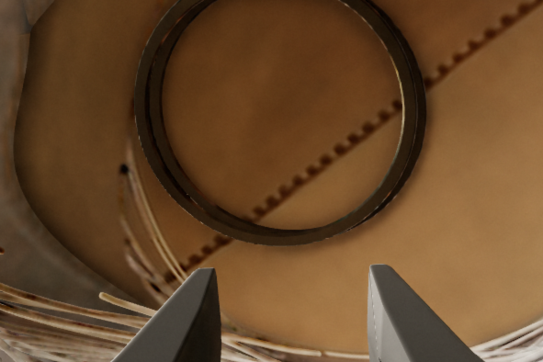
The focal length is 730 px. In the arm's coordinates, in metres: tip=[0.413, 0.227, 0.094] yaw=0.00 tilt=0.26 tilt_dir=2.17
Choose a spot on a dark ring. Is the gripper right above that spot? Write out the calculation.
Dark ring: pixel (404, 80)
Spot straight below the gripper: (349, 96)
Gap right in the picture ≈ 0.017 m
Gap up in the picture ≈ 0.007 m
Picture right, in the arm's axes = (cos(yaw), sin(yaw)) = (cos(0.00), sin(0.00)) = (1.000, 0.000)
Picture up, in the arm's axes = (-sin(yaw), cos(yaw)) = (0.000, 1.000)
Move = gap right · picture right + gap up · picture up = 0.017 · (1.000, 0.000) + 0.007 · (0.000, 1.000) = (0.017, 0.007) m
Goal = tip + move = (0.413, 0.227) + (0.017, 0.007) = (0.430, 0.234) m
Length of the move = √(0.017² + 0.007²) = 0.018 m
Lined up (within 0.02 m)? 0.018 < 0.02, so yes
